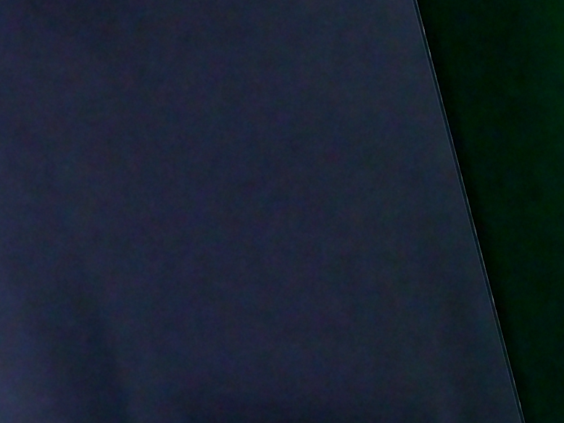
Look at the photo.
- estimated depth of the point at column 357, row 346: 181 mm
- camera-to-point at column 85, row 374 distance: 184 mm
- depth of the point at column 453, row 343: 180 mm
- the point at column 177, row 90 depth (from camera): 174 mm
